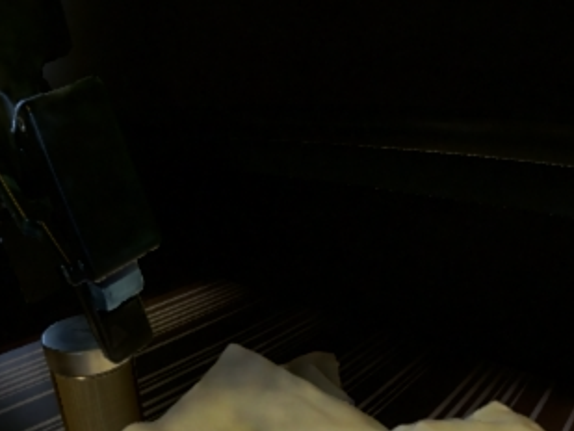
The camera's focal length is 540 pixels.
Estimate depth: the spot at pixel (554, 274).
327 millimeters
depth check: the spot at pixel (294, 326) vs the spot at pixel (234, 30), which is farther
the spot at pixel (294, 326)
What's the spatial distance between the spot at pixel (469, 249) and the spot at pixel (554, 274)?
65 millimeters
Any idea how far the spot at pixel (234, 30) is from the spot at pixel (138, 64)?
84 millimeters
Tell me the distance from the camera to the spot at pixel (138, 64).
301 millimeters
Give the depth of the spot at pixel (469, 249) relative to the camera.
367 millimeters
